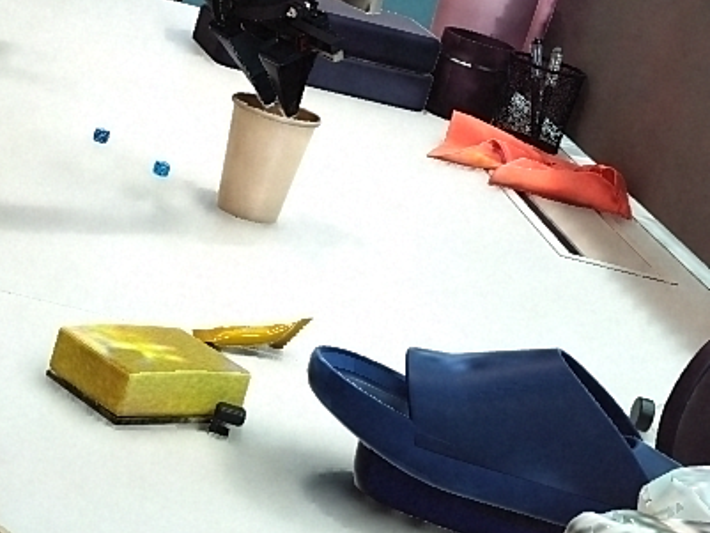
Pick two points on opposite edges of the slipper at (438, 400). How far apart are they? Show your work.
Physical span ≈ 19.2 cm
Opposite edges: (308, 363), (638, 459)
Apparent span = √((638 - 308)² + (459 - 363)²) = 344 px
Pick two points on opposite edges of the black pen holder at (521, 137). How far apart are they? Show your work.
Physical span ≈ 8.1 cm
Opposite edges: (501, 86), (568, 113)
Apparent span = √((568 - 501)² + (113 - 86)²) = 72 px
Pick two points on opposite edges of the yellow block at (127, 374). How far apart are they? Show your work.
Physical span ≈ 12.3 cm
Opposite edges: (46, 374), (251, 374)
Apparent span = 251 - 46 = 205 px
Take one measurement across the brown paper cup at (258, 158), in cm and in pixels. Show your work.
Physical span ≈ 6.2 cm
Opposite edges: (225, 149), (297, 170)
Apparent span = √((297 - 225)² + (170 - 149)²) = 75 px
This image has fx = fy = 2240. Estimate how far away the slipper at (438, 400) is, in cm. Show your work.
Distance from the camera = focal length × physical span / apparent span = 2240 × 19.2 / 344 = 125.0 cm
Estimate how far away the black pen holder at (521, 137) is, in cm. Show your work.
Distance from the camera = focal length × physical span / apparent span = 2240 × 8.1 / 72 = 252.0 cm
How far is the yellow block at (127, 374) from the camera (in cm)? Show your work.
Distance from the camera = focal length × physical span / apparent span = 2240 × 12.3 / 205 = 134.4 cm
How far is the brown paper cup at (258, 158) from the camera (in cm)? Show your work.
Distance from the camera = focal length × physical span / apparent span = 2240 × 6.2 / 75 = 185.2 cm
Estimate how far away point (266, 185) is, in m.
1.845
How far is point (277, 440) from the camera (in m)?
1.348
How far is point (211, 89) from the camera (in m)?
2.368
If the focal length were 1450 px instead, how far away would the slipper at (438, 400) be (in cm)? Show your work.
Distance from the camera = focal length × physical span / apparent span = 1450 × 19.2 / 344 = 80.9 cm
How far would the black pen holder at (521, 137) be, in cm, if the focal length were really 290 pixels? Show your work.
Distance from the camera = focal length × physical span / apparent span = 290 × 8.1 / 72 = 32.6 cm
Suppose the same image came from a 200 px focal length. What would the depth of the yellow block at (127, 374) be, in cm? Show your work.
Distance from the camera = focal length × physical span / apparent span = 200 × 12.3 / 205 = 12.0 cm
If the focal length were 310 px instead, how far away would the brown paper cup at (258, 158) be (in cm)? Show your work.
Distance from the camera = focal length × physical span / apparent span = 310 × 6.2 / 75 = 25.6 cm
